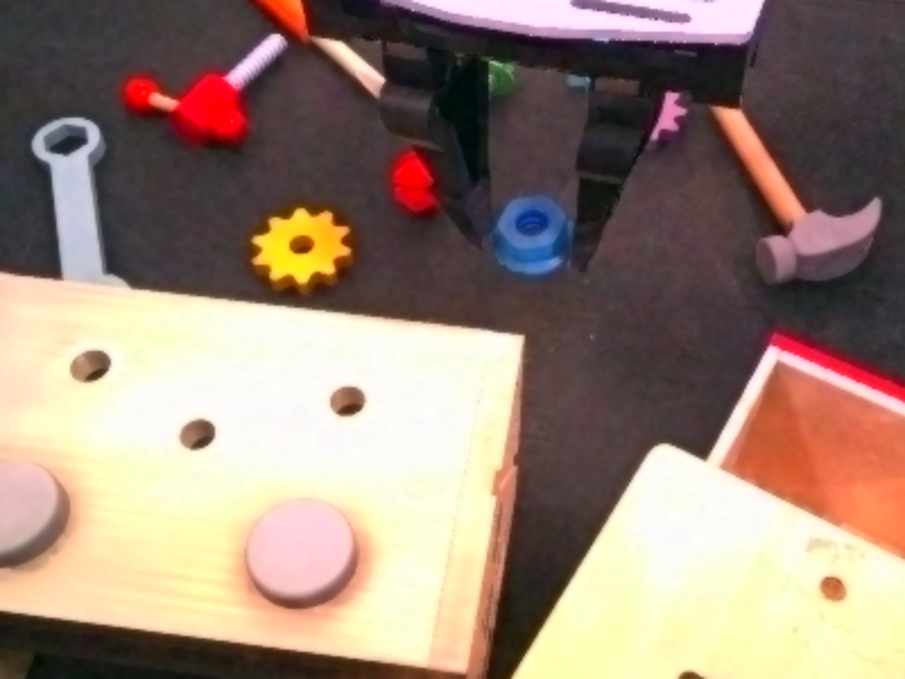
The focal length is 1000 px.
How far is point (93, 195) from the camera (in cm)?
55.8
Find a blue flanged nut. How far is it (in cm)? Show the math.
Pixel: (514, 216)
Edge pixels: (528, 275), (537, 197)
Apparent size = √((537 − 528)² + (275 − 197)²) = 79 px
Physical size ≈ 3.3 cm
Depth = focal length × physical size / apparent size = 1000 × 3.3 / 79 = 41.8 cm
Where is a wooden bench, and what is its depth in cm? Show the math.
Pixel: (426, 494)
Edge pixels: (147, 667), (196, 296)
Apparent size = √((196 − 147)² + (667 − 296)²) = 374 px
Physical size ≈ 13.2 cm
Depth = focal length × physical size / apparent size = 1000 × 13.2 / 374 = 35.3 cm
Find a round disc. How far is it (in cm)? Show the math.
Pixel: (277, 557)
Edge pixels: (251, 579), (352, 528)
Apparent size = √((352 − 251)² + (579 − 528)²) = 113 px
Physical size ≈ 3.3 cm
Depth = focal length × physical size / apparent size = 1000 × 3.3 / 113 = 29.2 cm
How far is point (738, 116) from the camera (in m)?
0.59
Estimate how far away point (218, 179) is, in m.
0.58
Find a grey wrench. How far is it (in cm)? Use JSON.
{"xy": [84, 216], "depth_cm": 54.6}
